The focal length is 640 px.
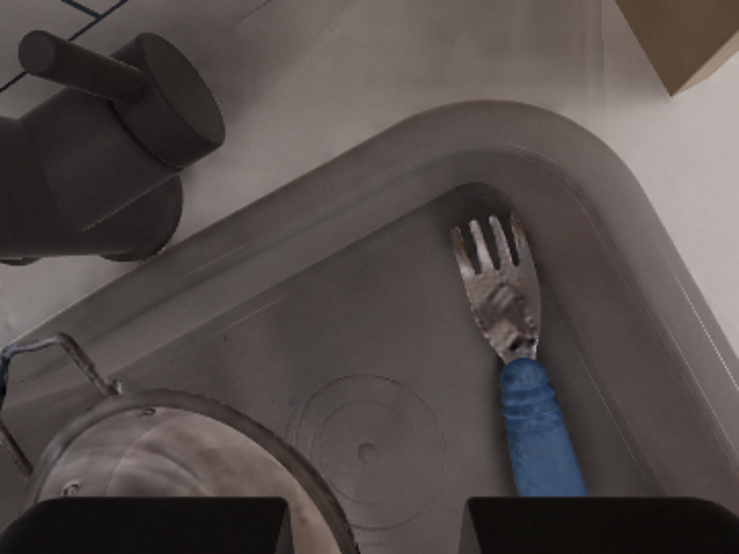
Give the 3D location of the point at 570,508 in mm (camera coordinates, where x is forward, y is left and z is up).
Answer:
(46, -14, -16)

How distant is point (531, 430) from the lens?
0.694 ft

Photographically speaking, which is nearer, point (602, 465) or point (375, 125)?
point (375, 125)

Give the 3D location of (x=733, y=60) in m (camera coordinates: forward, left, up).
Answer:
(0.146, -0.083, 0.050)

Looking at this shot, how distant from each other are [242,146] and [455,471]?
137 millimetres

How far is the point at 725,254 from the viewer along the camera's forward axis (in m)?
0.150

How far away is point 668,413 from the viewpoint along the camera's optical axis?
0.569 ft

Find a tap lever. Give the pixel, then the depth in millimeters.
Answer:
[152,95], 126 millimeters

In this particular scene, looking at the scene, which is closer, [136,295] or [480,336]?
[136,295]

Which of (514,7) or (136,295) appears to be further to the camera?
(136,295)

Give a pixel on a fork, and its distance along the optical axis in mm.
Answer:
(512, 334), 222 mm

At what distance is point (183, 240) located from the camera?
0.181 m

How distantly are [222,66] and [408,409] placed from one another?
13.5cm

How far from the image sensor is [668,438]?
184 millimetres

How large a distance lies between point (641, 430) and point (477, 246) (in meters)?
0.078

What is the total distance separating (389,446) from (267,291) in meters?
0.074

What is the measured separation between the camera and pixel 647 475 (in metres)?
0.217

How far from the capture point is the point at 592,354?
217mm

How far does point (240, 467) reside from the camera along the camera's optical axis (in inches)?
6.76
